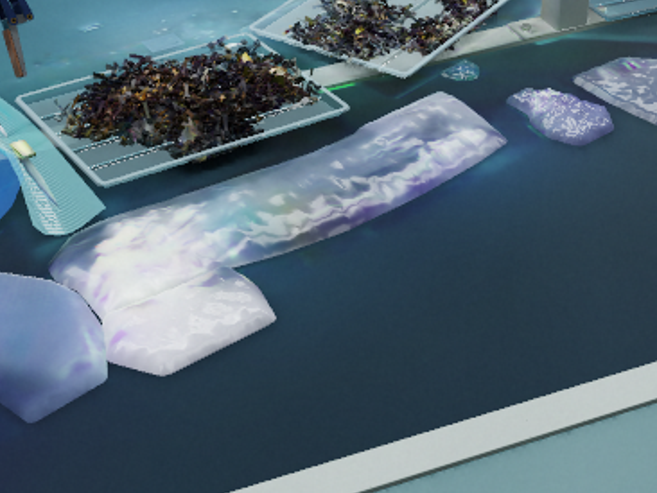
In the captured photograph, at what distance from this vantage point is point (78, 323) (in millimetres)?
1580

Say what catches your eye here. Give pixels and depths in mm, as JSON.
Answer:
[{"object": "clear plastic bag", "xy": [189, 244], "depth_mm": 1677}, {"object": "translucent tray", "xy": [291, 8], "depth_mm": 2127}, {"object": "crumpled bag", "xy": [560, 119], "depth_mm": 1873}, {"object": "translucent teal ribbed sheet", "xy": [15, 124], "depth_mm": 1886}]

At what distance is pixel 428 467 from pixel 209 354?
0.838 ft

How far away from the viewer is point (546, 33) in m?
2.061

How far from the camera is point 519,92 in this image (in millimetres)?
1932

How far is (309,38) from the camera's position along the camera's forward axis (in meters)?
2.042

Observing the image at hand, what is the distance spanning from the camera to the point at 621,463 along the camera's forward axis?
1430 mm

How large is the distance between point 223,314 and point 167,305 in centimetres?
5.6

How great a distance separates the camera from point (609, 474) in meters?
1.419

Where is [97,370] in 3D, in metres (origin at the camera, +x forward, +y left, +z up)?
(1.526, 0.214, -0.115)

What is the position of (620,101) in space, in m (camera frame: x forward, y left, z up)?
(1.925, -0.340, 0.169)

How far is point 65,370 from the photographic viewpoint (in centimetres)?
152.3

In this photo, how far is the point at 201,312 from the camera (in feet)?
5.188
